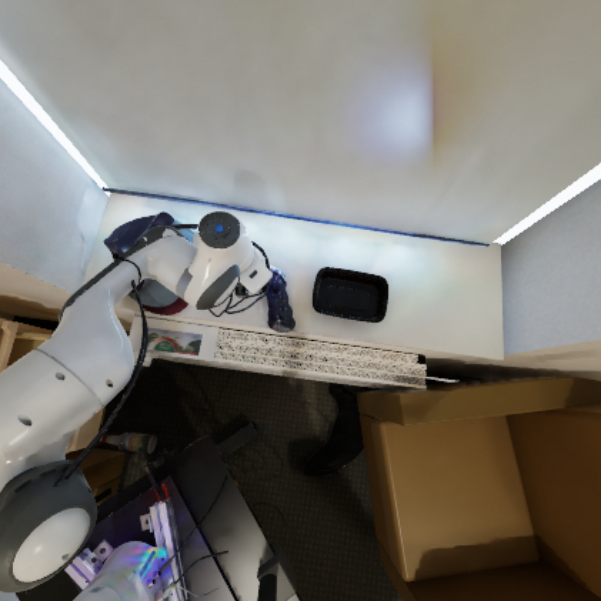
Using depth, how far is the black tray at (361, 289) from the spot at (587, 34)? Round it.
Answer:
~63cm
distance camera the black tray at (361, 289)
Round it.
Answer:
~93cm
Work out whether the spot at (2, 544) or the spot at (488, 406) is the more distant one.
Answer:
the spot at (488, 406)
At what distance from the camera does the spot at (596, 423) appear? Round it.
Answer:
~83cm
Please report the distance between the lens and the spot at (72, 393). Round it.
Answer:
~33cm
